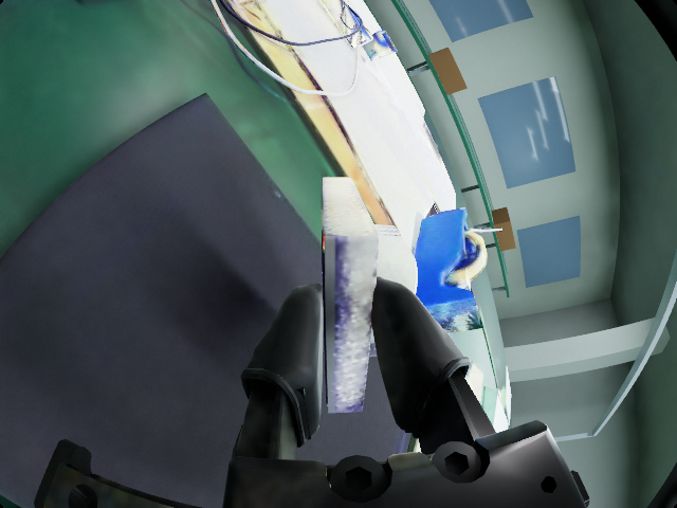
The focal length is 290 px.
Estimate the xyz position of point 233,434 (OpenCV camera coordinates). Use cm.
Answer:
(-6.1, 10.4, 13.7)

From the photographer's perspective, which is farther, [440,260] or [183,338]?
[440,260]

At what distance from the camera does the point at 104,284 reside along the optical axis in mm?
102

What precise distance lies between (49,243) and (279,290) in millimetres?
145

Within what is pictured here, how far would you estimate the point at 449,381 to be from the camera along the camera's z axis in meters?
0.049

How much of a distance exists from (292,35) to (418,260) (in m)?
0.377

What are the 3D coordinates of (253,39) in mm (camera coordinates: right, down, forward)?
(-91, -229, 242)

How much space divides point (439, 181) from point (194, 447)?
77.5cm

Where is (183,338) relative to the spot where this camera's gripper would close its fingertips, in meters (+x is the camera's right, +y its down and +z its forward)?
(-0.082, 0.033, 0.028)

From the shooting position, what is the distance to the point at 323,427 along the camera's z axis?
0.197 m

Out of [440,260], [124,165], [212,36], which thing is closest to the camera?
[124,165]

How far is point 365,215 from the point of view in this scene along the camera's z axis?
9.7 centimetres

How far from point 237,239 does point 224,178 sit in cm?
4.1

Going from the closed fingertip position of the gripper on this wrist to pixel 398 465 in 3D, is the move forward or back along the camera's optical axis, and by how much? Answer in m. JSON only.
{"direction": "back", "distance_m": 0.081}

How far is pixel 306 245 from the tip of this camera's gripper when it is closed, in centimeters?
12.8

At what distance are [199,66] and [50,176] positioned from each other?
0.497 ft

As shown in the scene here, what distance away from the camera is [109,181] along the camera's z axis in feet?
0.360

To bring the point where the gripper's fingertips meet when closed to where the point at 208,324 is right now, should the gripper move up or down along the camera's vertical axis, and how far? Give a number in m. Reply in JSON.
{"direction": "down", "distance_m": 0.028}

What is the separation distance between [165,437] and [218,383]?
44 mm

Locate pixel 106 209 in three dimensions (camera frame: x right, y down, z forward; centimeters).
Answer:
(-11.2, -2.2, 10.8)

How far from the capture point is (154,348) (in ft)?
0.382

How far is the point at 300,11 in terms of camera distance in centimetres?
32.7

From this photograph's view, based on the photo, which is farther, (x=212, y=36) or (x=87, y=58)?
(x=212, y=36)

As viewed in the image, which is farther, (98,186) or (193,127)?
(193,127)

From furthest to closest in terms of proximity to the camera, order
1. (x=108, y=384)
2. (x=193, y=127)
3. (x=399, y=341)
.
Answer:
(x=193, y=127) > (x=108, y=384) > (x=399, y=341)

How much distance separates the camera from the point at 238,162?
18.5cm

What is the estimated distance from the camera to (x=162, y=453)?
0.331 ft
